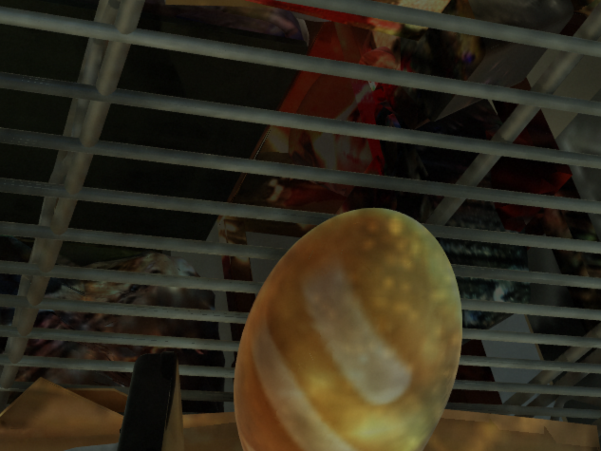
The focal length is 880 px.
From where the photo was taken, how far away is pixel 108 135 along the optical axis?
76.9 centimetres

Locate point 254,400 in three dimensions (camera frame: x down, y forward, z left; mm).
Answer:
(48, 251, 13)

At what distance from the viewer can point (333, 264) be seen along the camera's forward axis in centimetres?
22.2

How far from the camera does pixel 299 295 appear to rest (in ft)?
0.746

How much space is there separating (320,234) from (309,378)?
0.037 meters

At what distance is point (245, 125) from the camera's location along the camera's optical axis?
2.587ft

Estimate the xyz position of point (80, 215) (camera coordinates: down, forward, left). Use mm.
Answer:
(-10, 853, 216)

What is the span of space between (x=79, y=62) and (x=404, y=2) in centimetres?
31.0

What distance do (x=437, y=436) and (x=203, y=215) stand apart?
1.777ft

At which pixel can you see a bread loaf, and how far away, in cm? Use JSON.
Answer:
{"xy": [335, 346], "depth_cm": 22.4}

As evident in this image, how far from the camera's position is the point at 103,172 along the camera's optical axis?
0.807 meters

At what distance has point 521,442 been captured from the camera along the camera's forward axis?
0.387 meters

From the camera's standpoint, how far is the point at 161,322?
0.835 metres

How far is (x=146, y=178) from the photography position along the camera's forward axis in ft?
2.703
